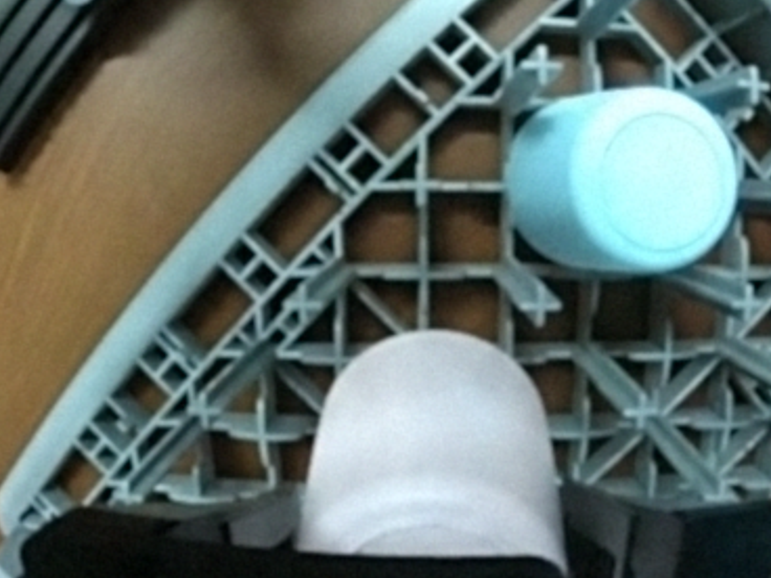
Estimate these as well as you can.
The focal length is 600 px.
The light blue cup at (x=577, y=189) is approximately 55 millimetres in width.
